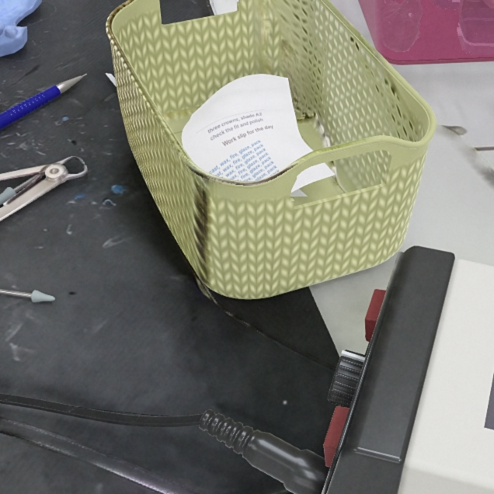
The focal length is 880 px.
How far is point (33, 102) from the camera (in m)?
0.530
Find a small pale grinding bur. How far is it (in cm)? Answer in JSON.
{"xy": [35, 297], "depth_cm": 42.2}
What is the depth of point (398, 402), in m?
0.292
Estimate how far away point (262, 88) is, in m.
0.499
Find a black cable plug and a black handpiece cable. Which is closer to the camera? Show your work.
Black cable plug: pixel (309, 470), depth ≈ 32.6 cm
Black handpiece cable: pixel (7, 398), depth ≈ 37.0 cm
Depths: 32.6 < 37.0
Closer: black cable plug
